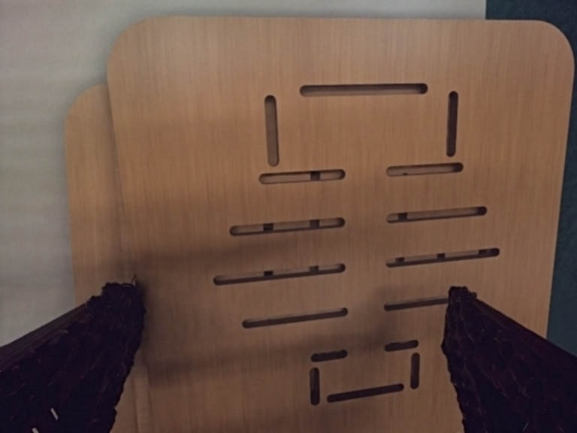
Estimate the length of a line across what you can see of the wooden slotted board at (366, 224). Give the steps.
True size ≈ 14.0 cm
Opposite edges: (127, 224), (558, 224)
Size in pixels = 558 - 127 = 431 px
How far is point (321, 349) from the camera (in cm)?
11.7
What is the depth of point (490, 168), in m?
0.115
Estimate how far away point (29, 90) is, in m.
0.100
